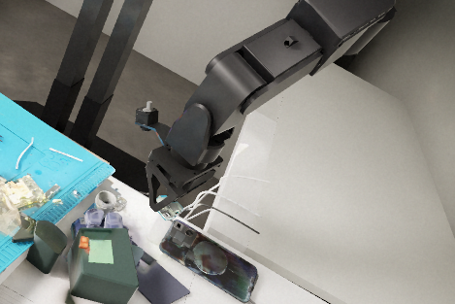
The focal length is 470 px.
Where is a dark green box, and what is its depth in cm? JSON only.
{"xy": [93, 252], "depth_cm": 59.5}
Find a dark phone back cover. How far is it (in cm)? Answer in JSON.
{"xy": [226, 277], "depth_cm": 72.7}
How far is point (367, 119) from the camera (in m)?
1.578
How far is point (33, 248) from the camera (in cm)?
59.4
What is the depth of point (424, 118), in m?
1.688
